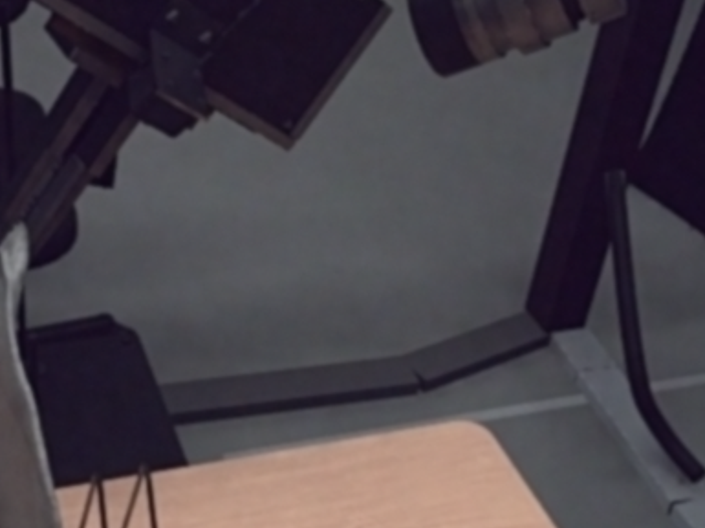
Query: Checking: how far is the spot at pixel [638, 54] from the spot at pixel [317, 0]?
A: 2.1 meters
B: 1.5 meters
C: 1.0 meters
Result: B
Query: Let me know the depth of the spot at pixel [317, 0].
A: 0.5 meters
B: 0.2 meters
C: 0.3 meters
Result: A
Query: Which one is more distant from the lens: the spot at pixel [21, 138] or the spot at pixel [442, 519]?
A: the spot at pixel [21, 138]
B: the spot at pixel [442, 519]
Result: A
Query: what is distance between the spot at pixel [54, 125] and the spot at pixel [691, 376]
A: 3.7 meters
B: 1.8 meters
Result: B
